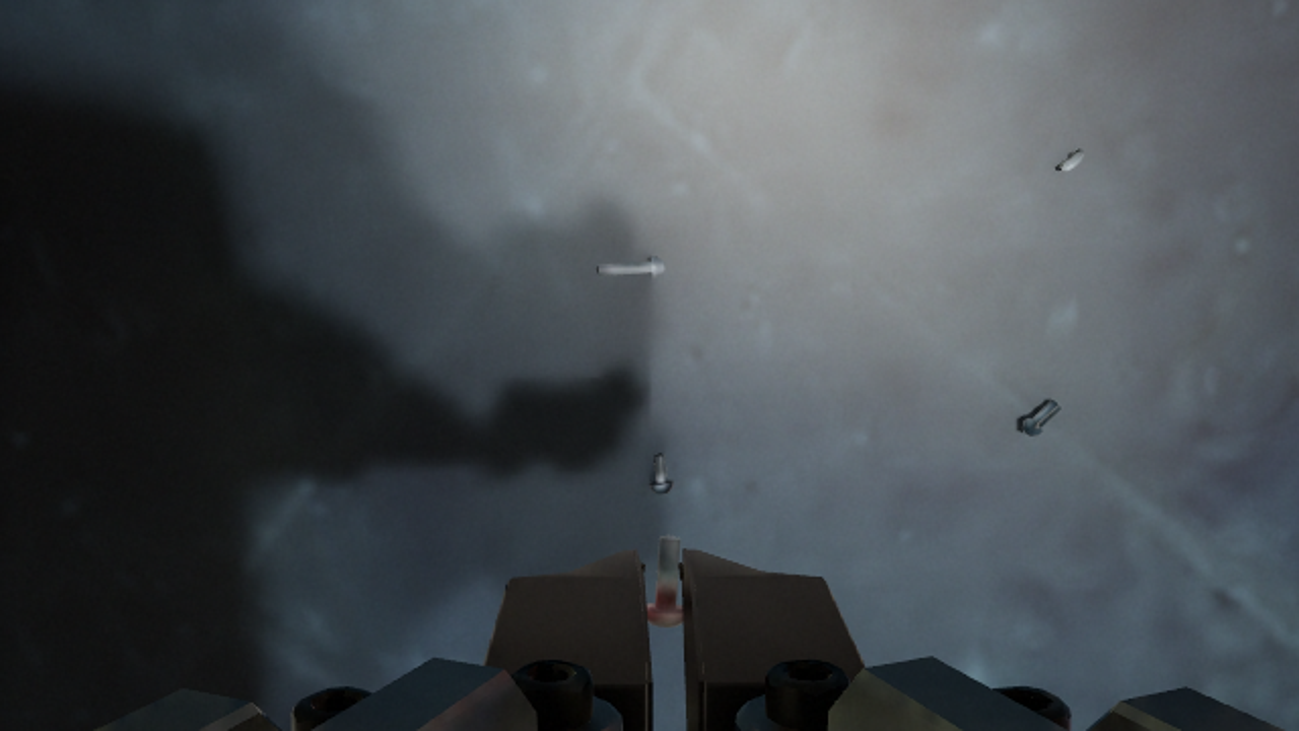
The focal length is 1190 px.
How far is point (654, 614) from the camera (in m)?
0.14
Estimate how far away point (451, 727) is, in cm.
6.0
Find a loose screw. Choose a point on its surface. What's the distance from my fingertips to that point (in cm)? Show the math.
Where the fingertips would meet: pixel (665, 569), depth: about 14.7 cm
Loose screw: pixel (668, 577), depth: about 14.2 cm
Forward = object depth - fingertip depth = 14.2 - 14.7 = -0.5 cm
Right of the fingertips: about 0.0 cm
Down from the fingertips: about 0.0 cm
Straight-line distance = sqrt(forward^2 + right^2 + down^2) = sqrt((-0.5)^2 + 0.0^2 + 0.0^2) = 0.5 cm
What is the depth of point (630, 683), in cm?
8.5
